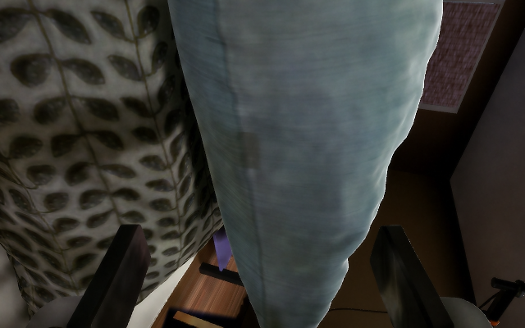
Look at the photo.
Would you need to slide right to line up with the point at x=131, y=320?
No.
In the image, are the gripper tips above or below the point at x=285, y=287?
Above.
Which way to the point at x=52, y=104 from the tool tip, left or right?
left
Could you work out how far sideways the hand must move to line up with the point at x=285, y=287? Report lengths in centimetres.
right by 1.7
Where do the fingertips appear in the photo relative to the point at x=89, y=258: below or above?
Above.
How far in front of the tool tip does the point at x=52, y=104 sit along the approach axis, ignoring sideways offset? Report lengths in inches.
2.1
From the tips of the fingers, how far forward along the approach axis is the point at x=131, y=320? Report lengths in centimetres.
13.1
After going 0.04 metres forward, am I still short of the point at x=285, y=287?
No.
